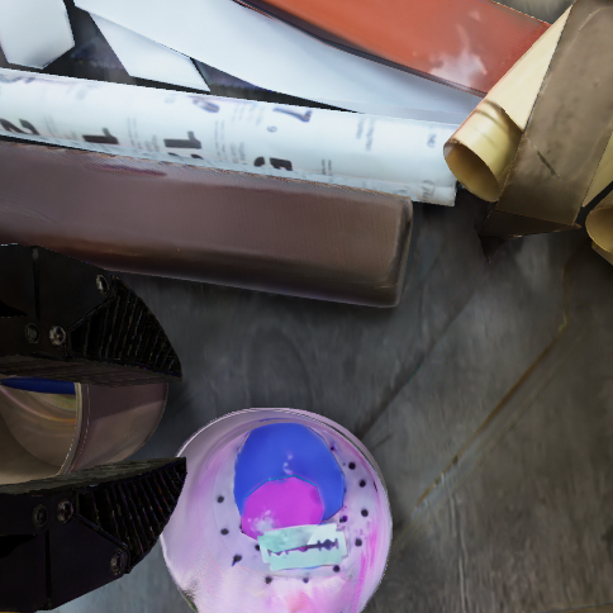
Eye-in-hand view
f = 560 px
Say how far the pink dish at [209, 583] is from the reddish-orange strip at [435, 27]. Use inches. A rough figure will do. Around 10 inches.
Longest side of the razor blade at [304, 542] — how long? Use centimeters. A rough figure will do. About 4 centimeters, I think.
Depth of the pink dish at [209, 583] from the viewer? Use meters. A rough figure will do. Approximately 0.26 meters.
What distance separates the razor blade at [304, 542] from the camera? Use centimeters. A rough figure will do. 27 centimeters from the camera.
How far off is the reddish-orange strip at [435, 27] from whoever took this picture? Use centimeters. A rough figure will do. Roughly 23 centimeters.
